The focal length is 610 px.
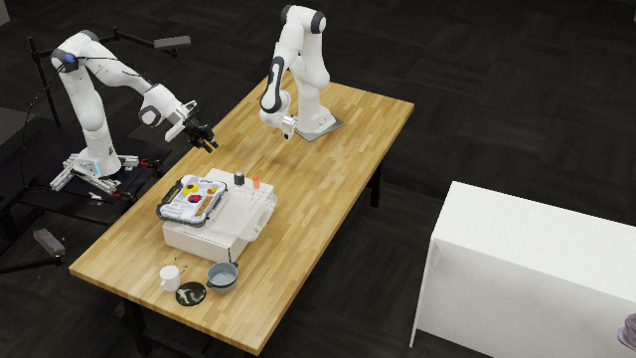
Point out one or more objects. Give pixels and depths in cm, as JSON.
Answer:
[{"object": "black pot lid", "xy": [184, 295], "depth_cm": 241.7}, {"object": "open tool case", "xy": [238, 206], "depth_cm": 265.8}, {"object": "white round container", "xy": [172, 272], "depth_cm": 241.7}, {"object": "grey toy pot", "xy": [223, 271], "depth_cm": 251.9}]

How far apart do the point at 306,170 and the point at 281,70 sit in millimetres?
546

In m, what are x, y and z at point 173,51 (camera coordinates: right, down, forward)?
(-0.702, -0.620, 2.942)

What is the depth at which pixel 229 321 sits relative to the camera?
7.683 ft

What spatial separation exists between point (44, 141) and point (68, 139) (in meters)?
0.119

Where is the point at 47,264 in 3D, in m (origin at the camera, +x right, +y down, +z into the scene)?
(-1.052, 0.330, 2.353)

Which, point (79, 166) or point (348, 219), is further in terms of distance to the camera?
point (348, 219)

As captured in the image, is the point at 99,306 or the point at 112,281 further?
the point at 99,306

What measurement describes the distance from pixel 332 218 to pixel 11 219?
198.1 cm

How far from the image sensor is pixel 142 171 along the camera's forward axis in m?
2.990

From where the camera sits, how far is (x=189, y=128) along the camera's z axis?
2.471 meters

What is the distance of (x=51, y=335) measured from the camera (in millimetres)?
3147

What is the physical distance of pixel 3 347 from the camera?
3090 millimetres

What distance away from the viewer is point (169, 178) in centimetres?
297.9

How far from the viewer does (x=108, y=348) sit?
3.092m

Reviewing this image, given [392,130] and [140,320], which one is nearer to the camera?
[140,320]

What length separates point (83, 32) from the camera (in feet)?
8.104

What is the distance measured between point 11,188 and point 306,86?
1517 millimetres
